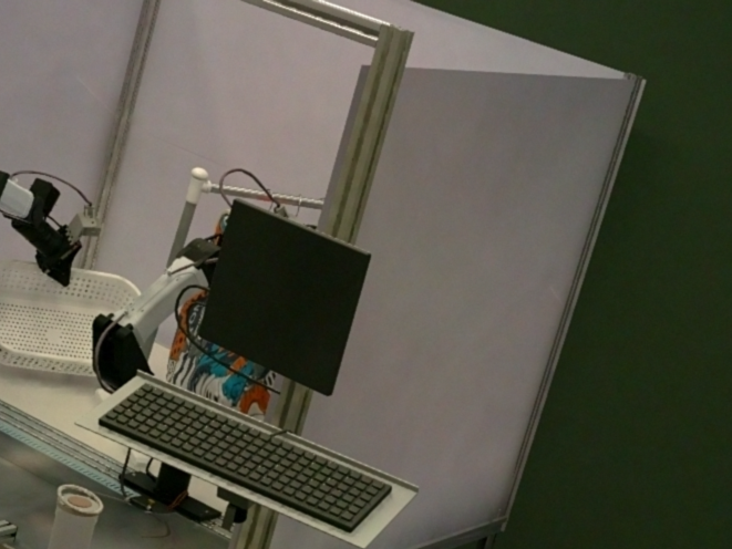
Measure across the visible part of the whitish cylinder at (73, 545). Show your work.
Actual span ≈ 6.2 cm
Edge pixels: (49, 541), (88, 548)
Span in the image = √((88 - 49)² + (548 - 541)²) = 40 px
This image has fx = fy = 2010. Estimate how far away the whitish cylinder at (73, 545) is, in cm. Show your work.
Depth = focal length × actual span / span in the image = 2010 × 6.2 / 40 = 311.6 cm
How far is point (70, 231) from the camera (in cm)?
426.3
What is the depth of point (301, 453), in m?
2.948
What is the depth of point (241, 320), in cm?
315.5
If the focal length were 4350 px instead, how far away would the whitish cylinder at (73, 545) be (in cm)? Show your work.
Depth = focal length × actual span / span in the image = 4350 × 6.2 / 40 = 674.2 cm
